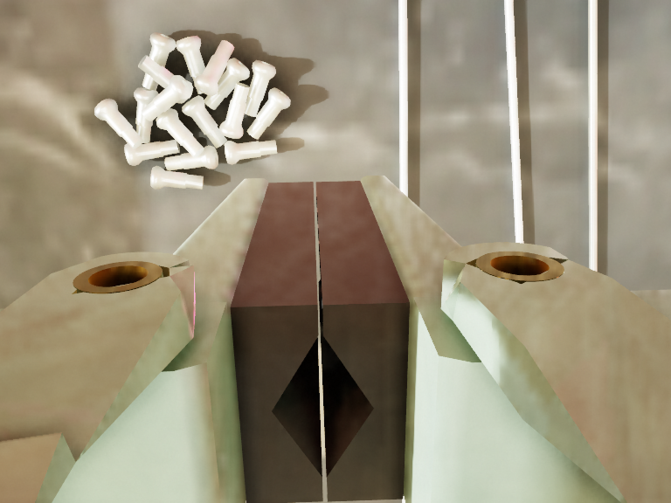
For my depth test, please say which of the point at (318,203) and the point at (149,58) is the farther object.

point at (149,58)

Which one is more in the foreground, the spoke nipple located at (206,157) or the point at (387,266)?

point at (387,266)

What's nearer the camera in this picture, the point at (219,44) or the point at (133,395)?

point at (133,395)

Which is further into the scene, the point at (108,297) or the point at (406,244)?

point at (406,244)

